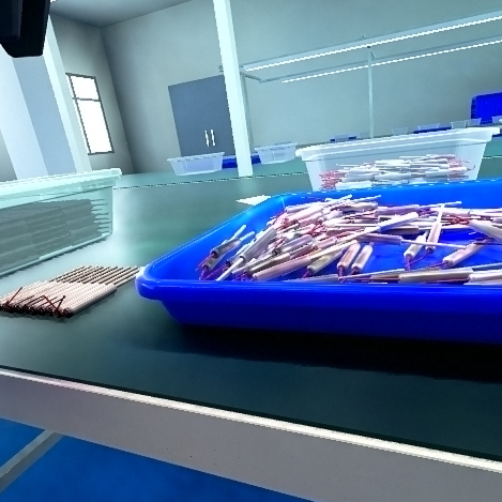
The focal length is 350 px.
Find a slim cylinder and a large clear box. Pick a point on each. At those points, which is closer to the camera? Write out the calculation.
Slim cylinder: at (395, 239), depth ≈ 21.8 cm
Large clear box: at (40, 230), depth ≈ 31.8 cm
Depths: 21.8 < 31.8
Closer: slim cylinder
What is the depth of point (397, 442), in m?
0.10
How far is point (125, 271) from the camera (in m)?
0.25
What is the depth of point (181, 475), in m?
0.98
